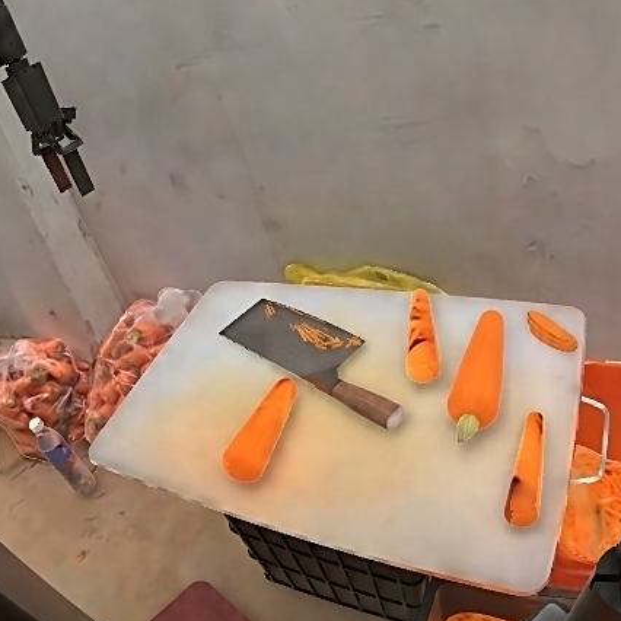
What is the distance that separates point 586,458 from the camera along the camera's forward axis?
2.326 feet

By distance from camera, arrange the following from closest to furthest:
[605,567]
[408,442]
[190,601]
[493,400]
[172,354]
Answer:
[605,567], [493,400], [408,442], [172,354], [190,601]

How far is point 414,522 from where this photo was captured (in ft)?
1.498

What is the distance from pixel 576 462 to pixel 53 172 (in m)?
0.928

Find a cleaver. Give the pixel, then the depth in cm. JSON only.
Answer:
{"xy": [263, 336], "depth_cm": 70.7}

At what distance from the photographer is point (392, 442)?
20.94 inches

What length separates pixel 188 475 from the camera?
56.3 centimetres

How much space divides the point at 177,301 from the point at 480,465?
771mm

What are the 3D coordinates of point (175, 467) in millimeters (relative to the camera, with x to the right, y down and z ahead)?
(-153, 179, 577)

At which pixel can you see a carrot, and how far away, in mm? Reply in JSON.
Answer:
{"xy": [529, 487], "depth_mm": 422}

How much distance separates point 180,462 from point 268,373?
156 mm

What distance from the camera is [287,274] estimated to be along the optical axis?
1.024 m

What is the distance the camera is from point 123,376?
1.068m

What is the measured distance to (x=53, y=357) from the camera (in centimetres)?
120.5

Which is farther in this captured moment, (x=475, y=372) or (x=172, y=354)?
(x=172, y=354)

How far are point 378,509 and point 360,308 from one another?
29.7 centimetres

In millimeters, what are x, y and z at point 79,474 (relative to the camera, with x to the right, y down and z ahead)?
(-531, 378, 1110)

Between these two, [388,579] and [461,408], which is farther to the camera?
[388,579]

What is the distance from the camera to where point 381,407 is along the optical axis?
0.545 metres
